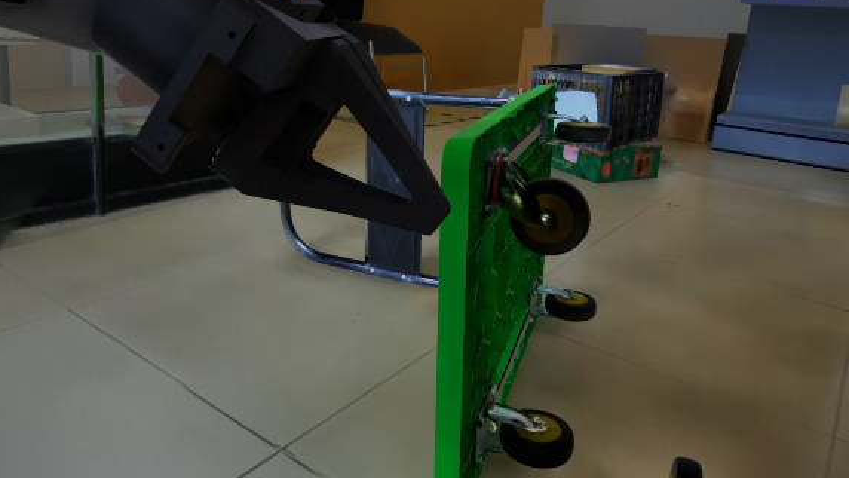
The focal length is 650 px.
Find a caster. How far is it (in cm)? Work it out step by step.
Position in the image: (539, 208)
Endpoints: (485, 179), (584, 236)
Apparent size = √((584 − 485)² + (236 − 179)²) = 114 px
True size ≈ 13.1 cm
Distance from the camera = focal length × true size / apparent size = 650 × 13.1 / 114 = 74.7 cm
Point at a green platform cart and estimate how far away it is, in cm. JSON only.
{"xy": [471, 395], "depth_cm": 78.2}
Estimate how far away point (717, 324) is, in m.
1.373
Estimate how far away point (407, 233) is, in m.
1.430
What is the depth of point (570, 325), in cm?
132.7
